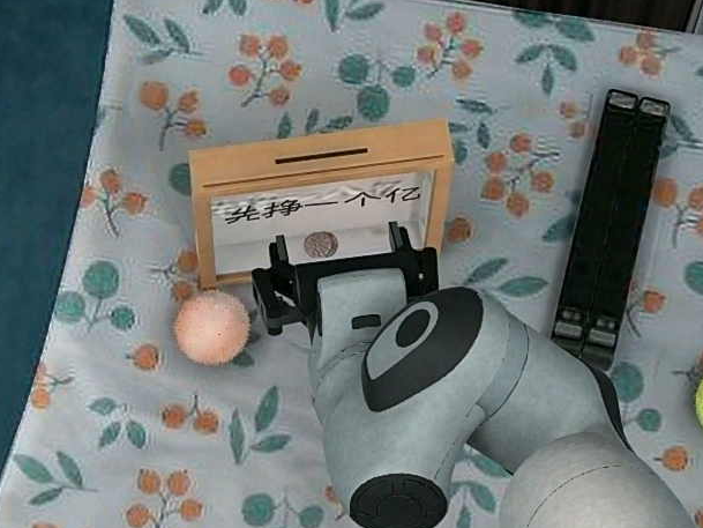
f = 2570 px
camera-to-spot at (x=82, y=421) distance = 228 centimetres
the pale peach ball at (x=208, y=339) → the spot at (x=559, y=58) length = 44 centimetres
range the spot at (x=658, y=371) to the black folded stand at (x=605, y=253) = 12 centimetres
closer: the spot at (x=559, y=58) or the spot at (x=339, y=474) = the spot at (x=339, y=474)
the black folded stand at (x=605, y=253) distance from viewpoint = 232 centimetres
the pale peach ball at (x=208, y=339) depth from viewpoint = 226 centimetres
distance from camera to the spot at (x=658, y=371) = 231 centimetres
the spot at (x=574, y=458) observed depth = 161 centimetres
